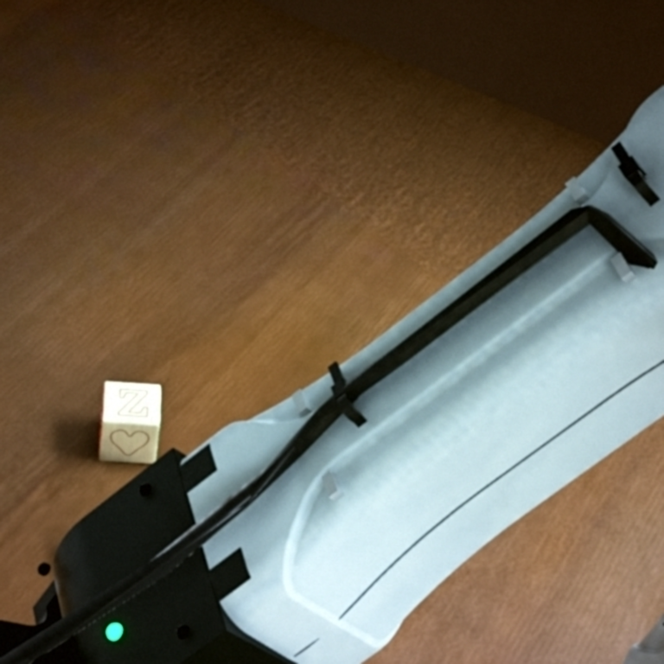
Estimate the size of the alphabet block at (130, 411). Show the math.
Actual size ≈ 4.1 cm
Edge pixels: (128, 461), (132, 383)
Size in pixels = √((132 − 128)² + (461 − 383)²) = 78 px
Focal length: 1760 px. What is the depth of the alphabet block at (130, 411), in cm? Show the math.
Depth = focal length × actual size / size in pixels = 1760 × 4.1 / 78 = 92.5 cm
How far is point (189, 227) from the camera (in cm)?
107.5
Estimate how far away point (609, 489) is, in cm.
96.0
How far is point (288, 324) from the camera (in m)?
1.022
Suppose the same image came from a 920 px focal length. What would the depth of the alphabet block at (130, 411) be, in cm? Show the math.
Depth = focal length × actual size / size in pixels = 920 × 4.1 / 78 = 48.4 cm
